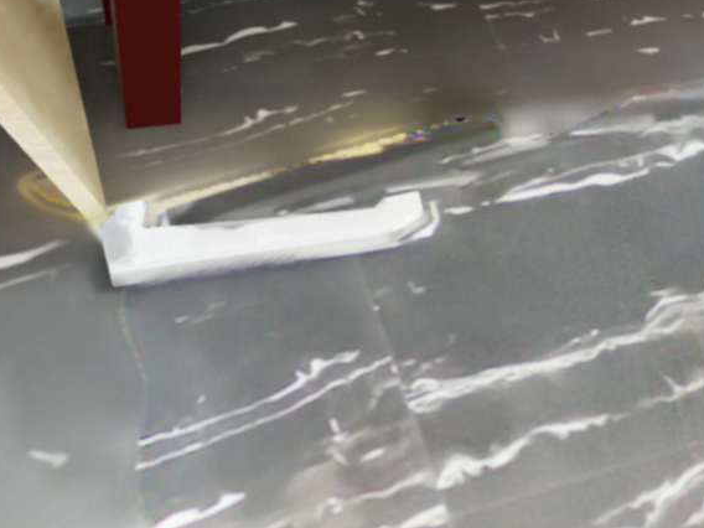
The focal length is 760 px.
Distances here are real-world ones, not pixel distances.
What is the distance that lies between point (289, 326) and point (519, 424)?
0.18 metres

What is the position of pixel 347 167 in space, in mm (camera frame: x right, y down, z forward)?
(-4, -82, 647)

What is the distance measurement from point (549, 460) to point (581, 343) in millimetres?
103

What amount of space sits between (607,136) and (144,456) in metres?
0.51

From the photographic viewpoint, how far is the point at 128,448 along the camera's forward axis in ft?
1.63

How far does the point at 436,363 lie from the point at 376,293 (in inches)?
2.82

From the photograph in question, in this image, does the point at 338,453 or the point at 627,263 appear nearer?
the point at 338,453

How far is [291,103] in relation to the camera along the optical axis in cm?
67.2

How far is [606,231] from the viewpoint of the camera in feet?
2.19

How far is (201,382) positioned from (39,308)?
126 mm

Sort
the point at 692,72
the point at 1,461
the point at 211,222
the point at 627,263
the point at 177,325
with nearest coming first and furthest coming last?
the point at 1,461 < the point at 177,325 < the point at 211,222 < the point at 627,263 < the point at 692,72

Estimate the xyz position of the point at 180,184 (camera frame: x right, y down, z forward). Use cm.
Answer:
(-13.7, -6.4, 60.8)

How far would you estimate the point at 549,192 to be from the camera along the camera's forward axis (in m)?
0.68

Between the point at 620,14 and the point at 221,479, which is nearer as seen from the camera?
the point at 221,479

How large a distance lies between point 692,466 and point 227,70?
0.50 m

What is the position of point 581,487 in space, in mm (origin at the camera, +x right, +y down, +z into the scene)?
(163, 159, 543)

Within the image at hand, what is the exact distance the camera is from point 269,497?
498mm

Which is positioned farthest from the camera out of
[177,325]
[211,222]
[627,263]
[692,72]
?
[692,72]

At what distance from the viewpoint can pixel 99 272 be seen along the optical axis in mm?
556

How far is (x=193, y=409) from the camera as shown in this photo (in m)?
0.52

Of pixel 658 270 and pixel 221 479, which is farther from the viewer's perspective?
pixel 658 270

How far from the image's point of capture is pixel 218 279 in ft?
1.87

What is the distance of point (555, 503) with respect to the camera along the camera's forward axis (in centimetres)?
53.3
